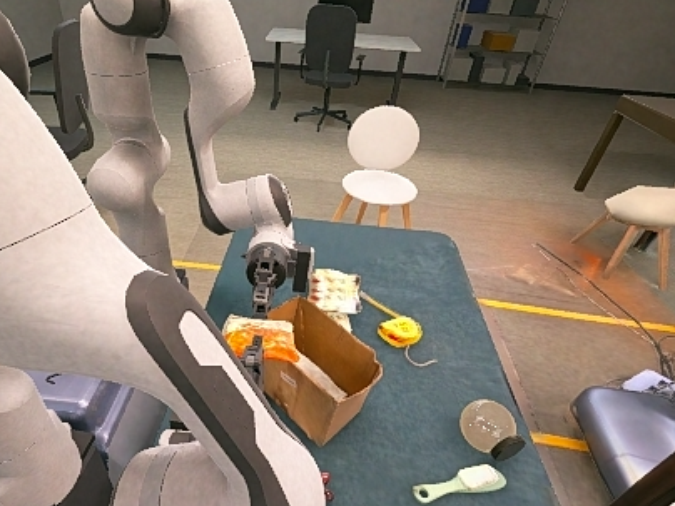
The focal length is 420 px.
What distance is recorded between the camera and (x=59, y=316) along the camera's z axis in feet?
0.691

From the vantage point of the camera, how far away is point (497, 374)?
977 millimetres

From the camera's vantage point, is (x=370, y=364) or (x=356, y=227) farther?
(x=356, y=227)

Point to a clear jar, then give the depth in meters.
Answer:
[490,423], 0.776 meters

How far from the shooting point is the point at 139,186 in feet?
2.528

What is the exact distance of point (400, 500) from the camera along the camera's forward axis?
70.7cm

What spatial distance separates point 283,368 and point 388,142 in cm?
193.2

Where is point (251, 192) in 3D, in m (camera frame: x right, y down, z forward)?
(-0.170, -0.115, 0.789)

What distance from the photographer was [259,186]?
79.2cm

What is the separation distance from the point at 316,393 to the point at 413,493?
0.767ft

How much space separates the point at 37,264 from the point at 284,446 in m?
0.212

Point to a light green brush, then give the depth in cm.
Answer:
(478, 475), 74.9 cm

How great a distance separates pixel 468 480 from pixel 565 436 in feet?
4.206

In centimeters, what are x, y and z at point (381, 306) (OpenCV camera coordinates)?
(10.5, 13.9, 109.6)

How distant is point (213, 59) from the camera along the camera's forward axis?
0.650 m

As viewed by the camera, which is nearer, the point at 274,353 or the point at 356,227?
the point at 274,353

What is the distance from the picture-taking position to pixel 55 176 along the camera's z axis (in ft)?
0.726

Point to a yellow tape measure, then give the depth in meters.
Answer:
[398,334], 0.985 meters

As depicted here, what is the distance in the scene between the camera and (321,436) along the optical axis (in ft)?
2.426
